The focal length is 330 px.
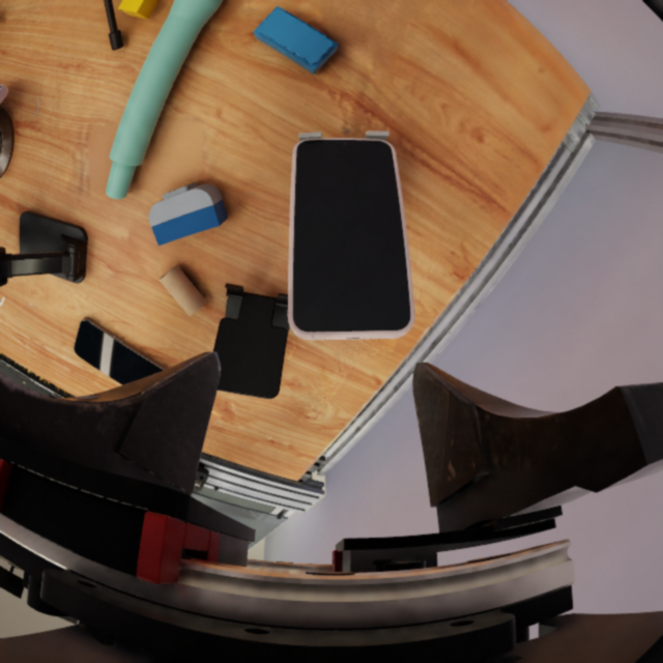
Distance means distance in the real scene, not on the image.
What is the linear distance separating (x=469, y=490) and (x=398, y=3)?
13.90 inches

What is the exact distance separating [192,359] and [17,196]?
373 millimetres

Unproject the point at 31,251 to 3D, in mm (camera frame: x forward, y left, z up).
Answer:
(266, 358, 96)

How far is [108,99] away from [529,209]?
1.516 feet

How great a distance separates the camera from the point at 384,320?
0.612 ft

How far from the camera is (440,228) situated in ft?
1.001

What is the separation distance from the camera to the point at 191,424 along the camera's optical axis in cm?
11.6

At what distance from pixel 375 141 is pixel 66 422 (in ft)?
0.791

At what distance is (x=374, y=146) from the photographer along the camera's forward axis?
0.688ft

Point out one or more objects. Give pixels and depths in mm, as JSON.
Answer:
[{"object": "pink edged phone", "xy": [349, 235], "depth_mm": 196}, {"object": "black phone stand", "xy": [248, 351], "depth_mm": 283}, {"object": "blue toy brick", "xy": [309, 55], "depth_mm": 194}, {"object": "mint green tube", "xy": [185, 20], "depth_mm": 156}, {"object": "small wooden cylinder", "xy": [174, 286], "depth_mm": 295}]

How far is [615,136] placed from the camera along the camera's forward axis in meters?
0.239

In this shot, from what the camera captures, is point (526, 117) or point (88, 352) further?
point (88, 352)

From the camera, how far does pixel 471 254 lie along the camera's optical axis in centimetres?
32.1

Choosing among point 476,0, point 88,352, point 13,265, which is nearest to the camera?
point 476,0

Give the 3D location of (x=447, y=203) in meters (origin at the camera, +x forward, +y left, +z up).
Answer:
(0.291, -0.113, 0.126)

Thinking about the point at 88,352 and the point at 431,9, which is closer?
the point at 431,9

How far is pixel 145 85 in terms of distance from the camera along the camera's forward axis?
0.599 ft

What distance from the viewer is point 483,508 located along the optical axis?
0.074m
